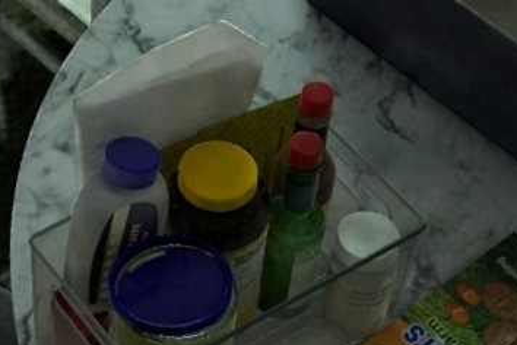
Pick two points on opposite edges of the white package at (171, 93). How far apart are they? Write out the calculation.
Real size ~ 15.1 cm
Opposite edges: (74, 141), (267, 47)
Size in pixels = sqrt((267 - 74)**2 + (141 - 47)**2) = 215 px
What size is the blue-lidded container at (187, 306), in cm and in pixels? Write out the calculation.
Real size ~ 8.5 cm
Opposite edges: (108, 284), (233, 284)
Size in pixels = 233 - 108 = 125 px
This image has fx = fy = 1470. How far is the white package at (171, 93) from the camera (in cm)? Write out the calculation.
Distance from the camera = focal length * real size / size in pixels = 1470 * 15.1 / 215 = 103.2 cm
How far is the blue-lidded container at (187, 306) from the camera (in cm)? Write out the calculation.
Distance from the camera = focal length * real size / size in pixels = 1470 * 8.5 / 125 = 100.0 cm
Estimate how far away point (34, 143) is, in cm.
125.8
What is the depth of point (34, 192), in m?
1.22
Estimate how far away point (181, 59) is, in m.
1.00
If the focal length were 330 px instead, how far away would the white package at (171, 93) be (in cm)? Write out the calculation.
Distance from the camera = focal length * real size / size in pixels = 330 * 15.1 / 215 = 23.2 cm
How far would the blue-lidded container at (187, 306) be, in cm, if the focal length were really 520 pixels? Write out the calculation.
Distance from the camera = focal length * real size / size in pixels = 520 * 8.5 / 125 = 35.4 cm
